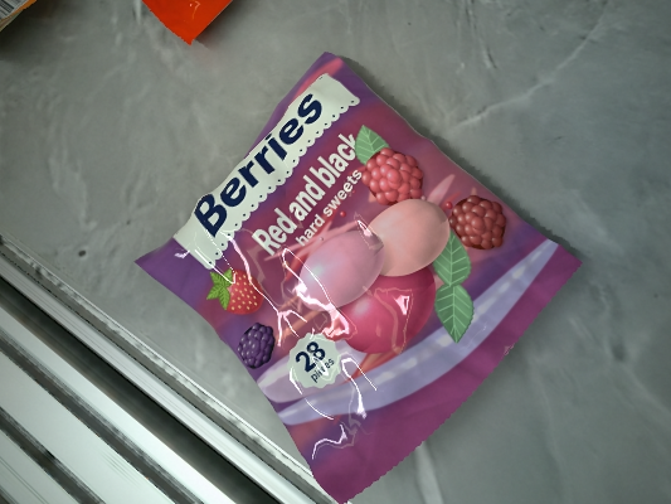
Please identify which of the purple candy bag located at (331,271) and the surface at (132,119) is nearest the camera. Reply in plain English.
Between the purple candy bag located at (331,271) and the surface at (132,119), the one closer to the camera is the purple candy bag located at (331,271).
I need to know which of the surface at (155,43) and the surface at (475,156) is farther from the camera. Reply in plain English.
Between the surface at (155,43) and the surface at (475,156), the greater distance from the camera belongs to the surface at (155,43).
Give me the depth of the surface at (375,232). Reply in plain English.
The surface at (375,232) appears at a camera distance of 9.1 inches.
